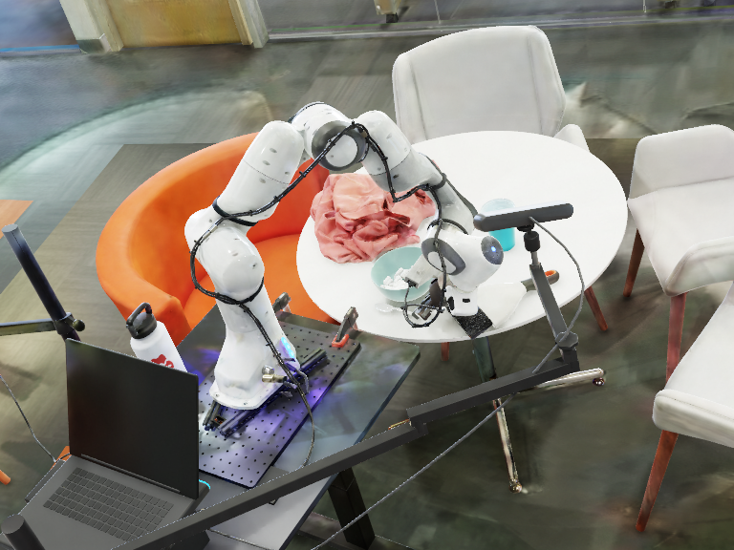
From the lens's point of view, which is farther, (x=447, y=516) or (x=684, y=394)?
(x=447, y=516)

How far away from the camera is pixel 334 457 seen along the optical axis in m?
1.664

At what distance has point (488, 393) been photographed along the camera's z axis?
1668 mm

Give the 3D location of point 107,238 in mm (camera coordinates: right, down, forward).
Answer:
(-788, -112, 3213)

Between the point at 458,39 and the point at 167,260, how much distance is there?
3.946 feet

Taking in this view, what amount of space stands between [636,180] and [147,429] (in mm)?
1835

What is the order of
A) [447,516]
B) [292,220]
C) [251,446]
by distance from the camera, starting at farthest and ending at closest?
[292,220] > [447,516] > [251,446]

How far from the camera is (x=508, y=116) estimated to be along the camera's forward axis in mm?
3591

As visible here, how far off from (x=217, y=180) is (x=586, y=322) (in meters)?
1.320

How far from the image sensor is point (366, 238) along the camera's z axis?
286.2 centimetres

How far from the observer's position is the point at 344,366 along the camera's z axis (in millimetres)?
2440

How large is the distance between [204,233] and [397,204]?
0.819 metres

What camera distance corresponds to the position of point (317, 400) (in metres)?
2.368

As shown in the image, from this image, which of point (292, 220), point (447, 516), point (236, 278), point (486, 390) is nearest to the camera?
point (486, 390)

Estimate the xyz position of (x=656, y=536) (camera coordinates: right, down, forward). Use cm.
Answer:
(78.6, 71.0, 287.7)

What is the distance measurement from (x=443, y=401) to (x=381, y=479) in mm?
1635

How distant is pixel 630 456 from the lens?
309.9 cm

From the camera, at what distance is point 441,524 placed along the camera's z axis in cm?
306.6

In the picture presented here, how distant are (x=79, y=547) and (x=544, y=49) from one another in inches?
87.45

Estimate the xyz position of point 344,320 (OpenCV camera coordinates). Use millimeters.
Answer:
(-53, 107, 2502)

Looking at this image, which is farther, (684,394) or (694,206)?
(694,206)

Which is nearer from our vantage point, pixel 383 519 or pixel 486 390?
pixel 486 390

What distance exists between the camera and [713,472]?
9.820 ft
